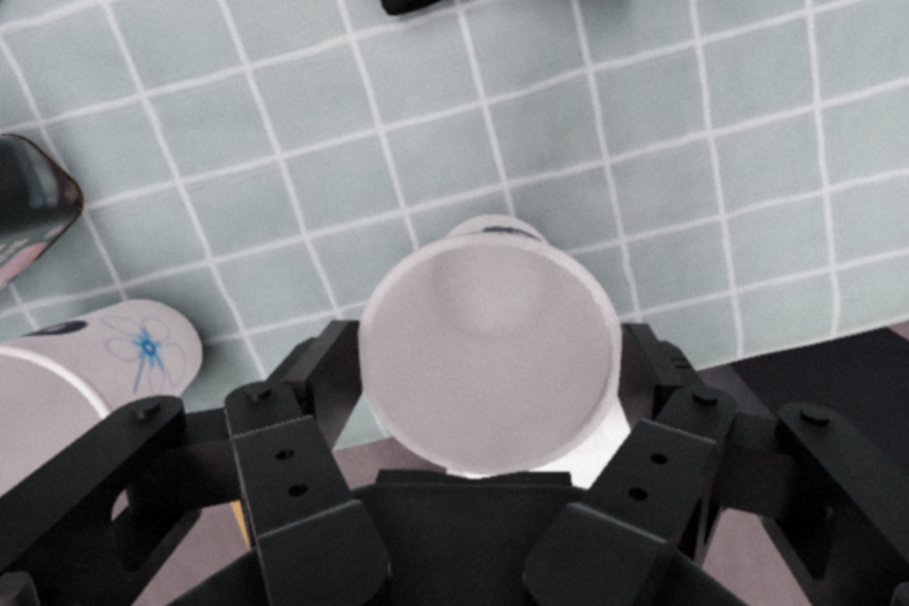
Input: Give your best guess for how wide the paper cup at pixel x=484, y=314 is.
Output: 0.073 m.
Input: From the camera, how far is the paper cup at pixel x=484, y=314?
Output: 0.226 m.
